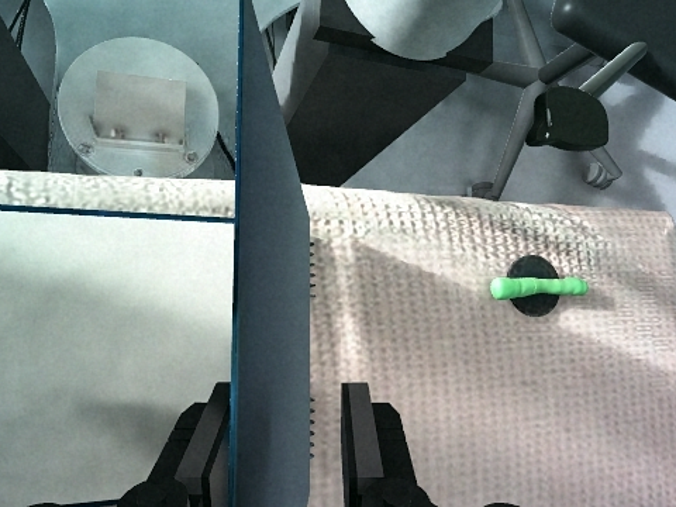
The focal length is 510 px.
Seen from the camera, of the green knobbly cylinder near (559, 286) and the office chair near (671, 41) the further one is the office chair.
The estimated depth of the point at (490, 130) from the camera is 141.2 cm.
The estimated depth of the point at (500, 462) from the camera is 45.7 cm.
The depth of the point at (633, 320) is 52.1 cm.
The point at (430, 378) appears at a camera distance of 44.7 cm.
